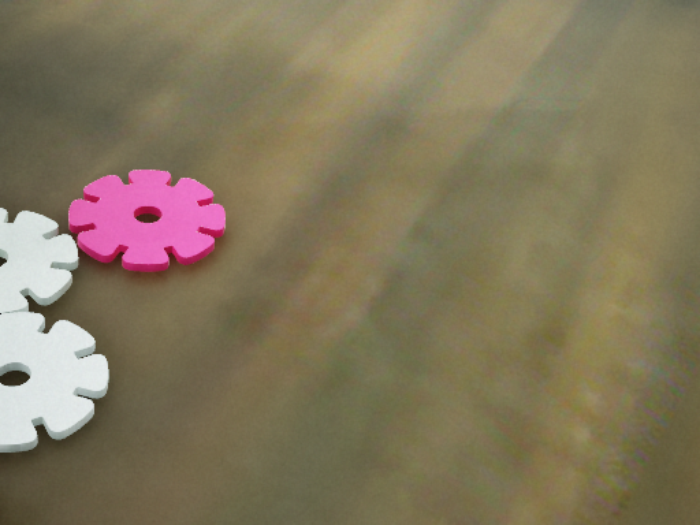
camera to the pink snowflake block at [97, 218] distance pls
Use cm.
Estimated at 23.5 cm.
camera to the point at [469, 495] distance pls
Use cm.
Estimated at 19.4 cm.
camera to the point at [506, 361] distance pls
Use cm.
Estimated at 22.1 cm.
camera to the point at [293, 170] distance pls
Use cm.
Estimated at 26.1 cm.
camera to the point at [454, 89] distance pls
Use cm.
Estimated at 29.8 cm.
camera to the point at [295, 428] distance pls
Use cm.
Estimated at 20.1 cm.
